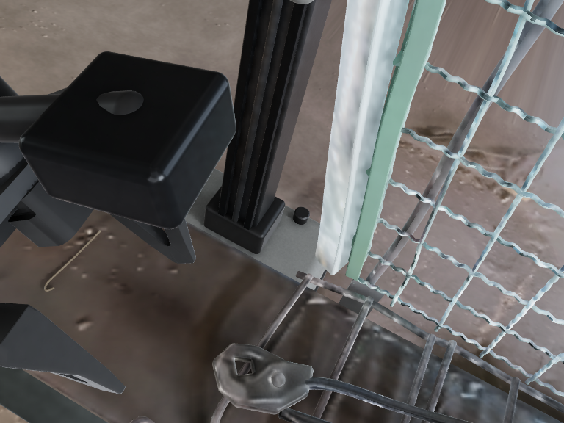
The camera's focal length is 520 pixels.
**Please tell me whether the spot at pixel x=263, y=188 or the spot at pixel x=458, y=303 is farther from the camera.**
spot at pixel x=263, y=188

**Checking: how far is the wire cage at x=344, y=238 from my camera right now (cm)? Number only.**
37

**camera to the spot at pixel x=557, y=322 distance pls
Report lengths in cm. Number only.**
32

